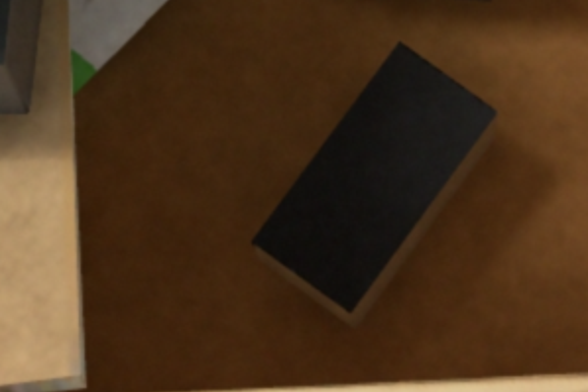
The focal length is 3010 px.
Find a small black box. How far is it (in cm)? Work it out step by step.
Position in the image: (372, 172)
Opposite edges: (300, 289), (454, 79)
Size in pixels = √((454 − 300)² + (289 − 79)²) = 260 px
True size ≈ 9.7 cm
Depth = focal length × true size ÷ size in pixels = 3010 × 9.7 ÷ 260 = 112.3 cm
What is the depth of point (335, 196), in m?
1.124
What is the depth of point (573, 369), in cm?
118.9
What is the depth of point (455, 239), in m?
1.194
